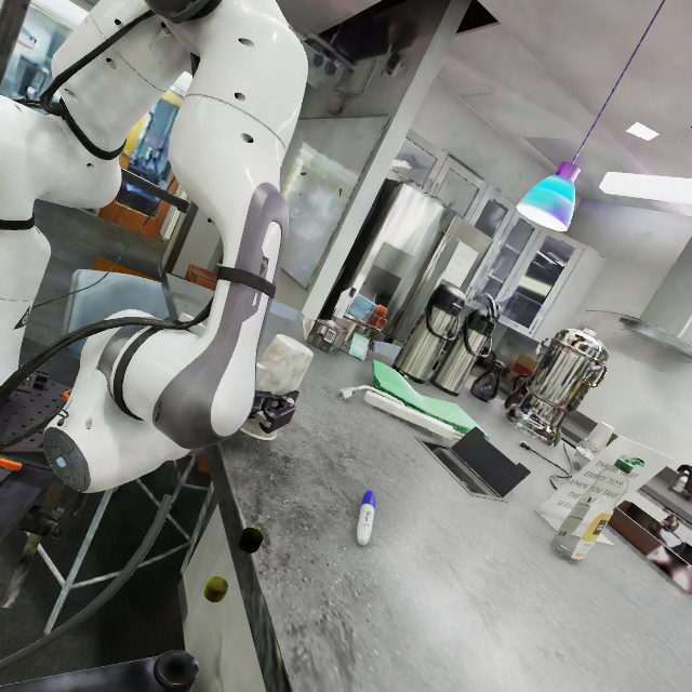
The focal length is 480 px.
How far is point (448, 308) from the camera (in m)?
1.765
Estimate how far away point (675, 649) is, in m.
0.799
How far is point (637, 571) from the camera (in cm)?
105.7
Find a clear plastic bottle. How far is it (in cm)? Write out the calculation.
Position in the image: (585, 513)
Endpoints: (561, 558), (627, 459)
Size in pixels = sqrt((627 - 561)**2 + (558 - 459)**2) = 119 px
Real size ~ 22.8 cm
Distance = focal length * real size / size in pixels = 480 * 22.8 / 119 = 92.0 cm
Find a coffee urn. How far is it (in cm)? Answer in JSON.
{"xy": [551, 383], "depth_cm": 187.2}
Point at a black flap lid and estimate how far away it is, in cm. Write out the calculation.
Position in the image: (468, 444)
Endpoints: (477, 474), (499, 450)
Size in pixels = sqrt((499 - 477)**2 + (474 - 450)**2) = 33 px
Real size ~ 8.1 cm
Distance = focal length * real size / size in pixels = 480 * 8.1 / 33 = 117.8 cm
